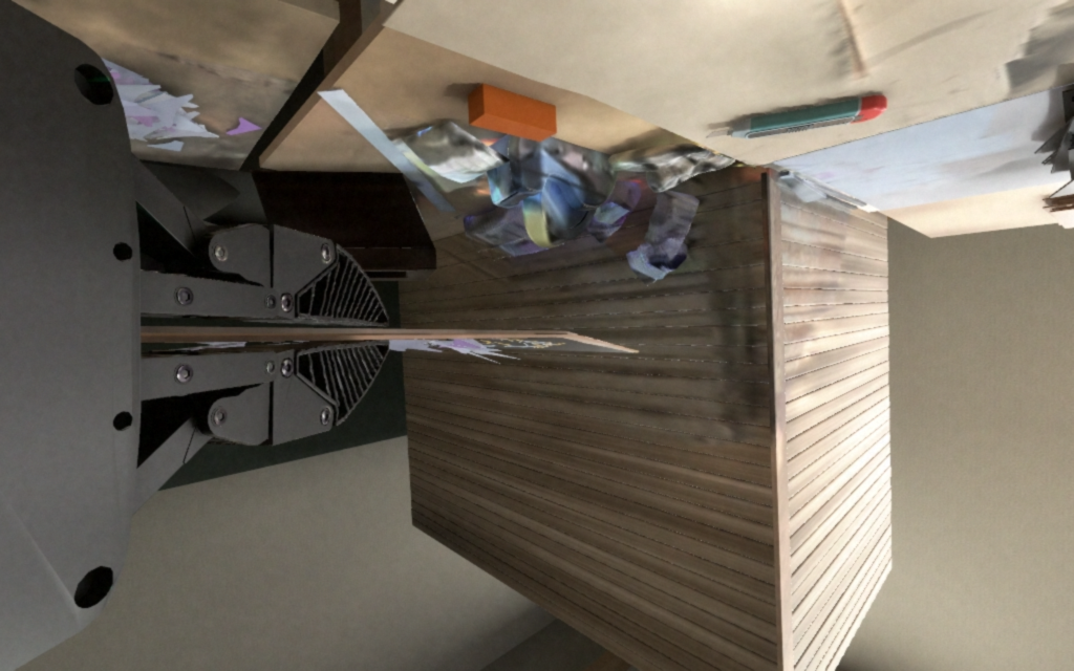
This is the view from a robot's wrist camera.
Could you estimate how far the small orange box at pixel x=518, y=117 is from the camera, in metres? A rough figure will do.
around 0.47 m
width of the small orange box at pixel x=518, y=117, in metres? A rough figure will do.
around 0.04 m
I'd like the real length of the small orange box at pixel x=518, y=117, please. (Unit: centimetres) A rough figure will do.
around 10 cm
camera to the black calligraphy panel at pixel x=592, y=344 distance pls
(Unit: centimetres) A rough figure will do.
around 36 cm
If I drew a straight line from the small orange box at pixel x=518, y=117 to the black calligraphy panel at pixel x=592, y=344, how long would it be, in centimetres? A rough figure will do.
around 26 cm
